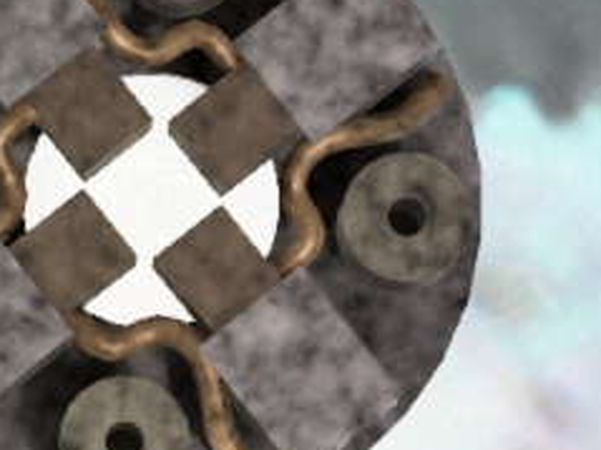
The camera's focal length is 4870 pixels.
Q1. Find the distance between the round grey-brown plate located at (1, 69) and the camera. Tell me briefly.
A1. Estimated at 44.4 centimeters.

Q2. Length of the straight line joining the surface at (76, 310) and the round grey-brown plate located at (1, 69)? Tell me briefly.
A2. About 2.3 centimeters apart.

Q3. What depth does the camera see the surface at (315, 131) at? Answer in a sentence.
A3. The surface at (315, 131) sits about 44.5 centimeters away.

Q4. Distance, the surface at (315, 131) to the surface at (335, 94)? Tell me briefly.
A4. ~0.4 centimeters

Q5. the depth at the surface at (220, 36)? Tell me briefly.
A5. 44.7 centimeters.

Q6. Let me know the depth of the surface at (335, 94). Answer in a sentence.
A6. The depth is 44.6 centimeters.

